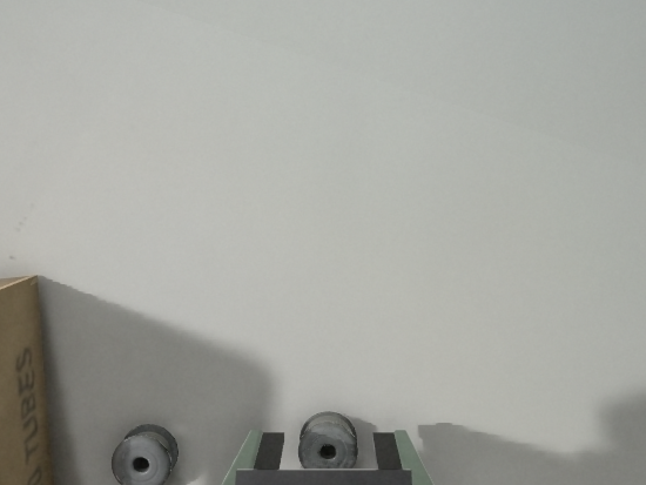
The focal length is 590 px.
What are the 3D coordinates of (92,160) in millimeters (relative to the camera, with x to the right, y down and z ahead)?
(-85, -30, 220)

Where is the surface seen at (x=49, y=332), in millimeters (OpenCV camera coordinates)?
(-104, 34, 228)

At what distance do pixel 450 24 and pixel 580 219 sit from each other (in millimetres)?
87

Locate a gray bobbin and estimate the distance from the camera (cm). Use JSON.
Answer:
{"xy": [336, 458], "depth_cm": 21.9}

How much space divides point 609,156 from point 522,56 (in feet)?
0.161

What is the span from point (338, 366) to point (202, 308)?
5.6 centimetres

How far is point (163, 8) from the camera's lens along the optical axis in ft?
0.702

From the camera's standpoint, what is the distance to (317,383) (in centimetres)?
22.8

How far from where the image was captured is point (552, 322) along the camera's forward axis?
0.224 meters

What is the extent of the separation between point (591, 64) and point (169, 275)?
0.174 meters

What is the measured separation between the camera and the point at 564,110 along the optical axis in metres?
0.216

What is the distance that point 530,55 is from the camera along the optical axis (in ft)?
0.701

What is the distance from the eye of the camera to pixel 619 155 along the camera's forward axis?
21.7 cm

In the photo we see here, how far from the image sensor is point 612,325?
8.83 inches

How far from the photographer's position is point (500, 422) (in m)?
0.229
